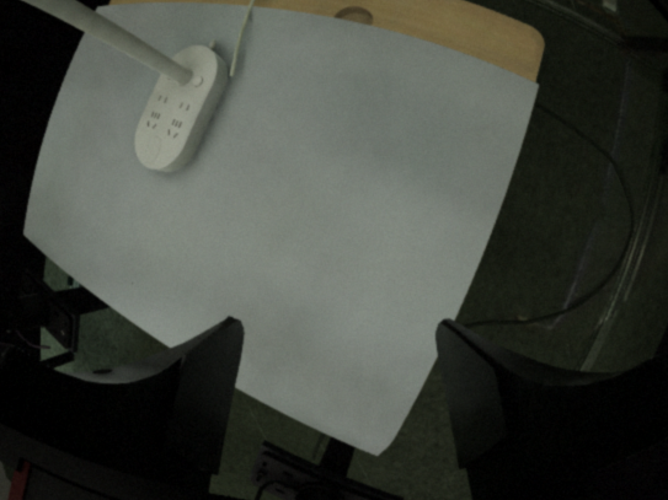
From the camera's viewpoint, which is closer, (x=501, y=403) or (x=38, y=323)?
(x=501, y=403)

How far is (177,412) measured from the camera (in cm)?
8.2

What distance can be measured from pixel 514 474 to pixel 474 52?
431 mm

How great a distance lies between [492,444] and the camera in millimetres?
81

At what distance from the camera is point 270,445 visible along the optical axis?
41.2cm

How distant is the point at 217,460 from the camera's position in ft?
0.349

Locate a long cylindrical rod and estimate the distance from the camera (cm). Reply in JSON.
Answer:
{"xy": [194, 68], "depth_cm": 37.2}

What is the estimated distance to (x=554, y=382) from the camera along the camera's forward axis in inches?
2.46

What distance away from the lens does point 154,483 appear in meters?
0.025

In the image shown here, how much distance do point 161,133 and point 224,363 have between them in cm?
37.3

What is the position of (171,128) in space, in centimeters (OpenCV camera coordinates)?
(-20.5, -15.3, 38.3)

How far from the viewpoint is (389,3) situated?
366mm

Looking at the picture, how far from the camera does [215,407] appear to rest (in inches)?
4.37

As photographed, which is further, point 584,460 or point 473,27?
point 473,27

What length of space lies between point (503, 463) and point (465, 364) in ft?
0.124

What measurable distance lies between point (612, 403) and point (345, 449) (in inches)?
20.96

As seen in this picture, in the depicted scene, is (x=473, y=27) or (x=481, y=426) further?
(x=473, y=27)

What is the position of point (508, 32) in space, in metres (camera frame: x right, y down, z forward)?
(0.221, -0.277, 0.337)
